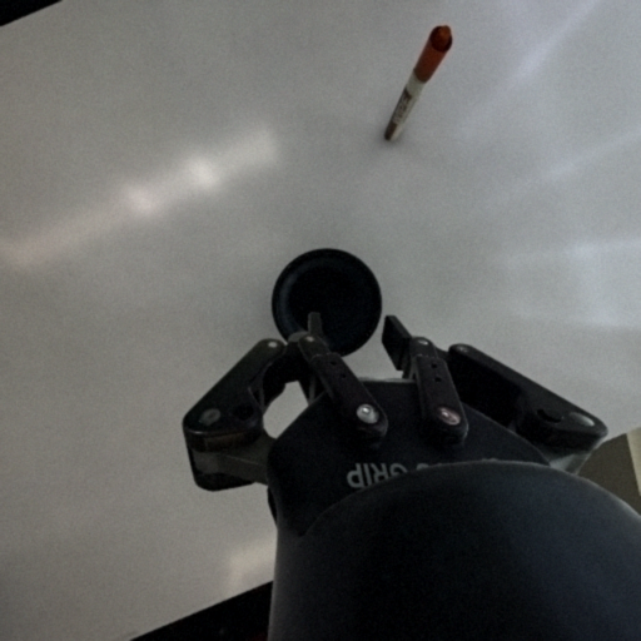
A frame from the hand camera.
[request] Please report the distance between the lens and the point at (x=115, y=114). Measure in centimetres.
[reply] 28.3
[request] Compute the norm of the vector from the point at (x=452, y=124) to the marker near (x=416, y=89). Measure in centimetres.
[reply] 11.6
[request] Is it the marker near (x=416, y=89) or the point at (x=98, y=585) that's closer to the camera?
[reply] marker near (x=416, y=89)
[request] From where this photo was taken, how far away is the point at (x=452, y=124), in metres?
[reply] 0.299
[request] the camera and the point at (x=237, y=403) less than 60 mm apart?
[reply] no
